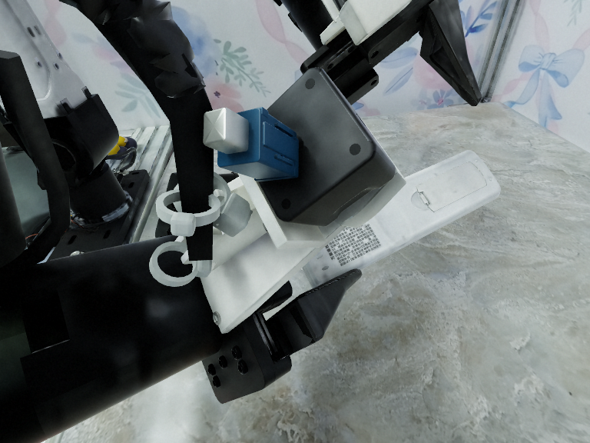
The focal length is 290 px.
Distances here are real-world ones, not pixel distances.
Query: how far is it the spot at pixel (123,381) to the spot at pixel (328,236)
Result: 85 mm
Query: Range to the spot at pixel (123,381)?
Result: 104 mm.
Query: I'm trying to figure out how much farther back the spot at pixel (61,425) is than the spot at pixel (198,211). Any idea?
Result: Close to 23 mm.
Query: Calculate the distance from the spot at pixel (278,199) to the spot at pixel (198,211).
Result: About 20 mm apart.
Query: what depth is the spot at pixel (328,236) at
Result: Estimated at 96 mm.
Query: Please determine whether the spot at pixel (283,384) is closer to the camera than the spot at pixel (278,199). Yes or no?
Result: No.
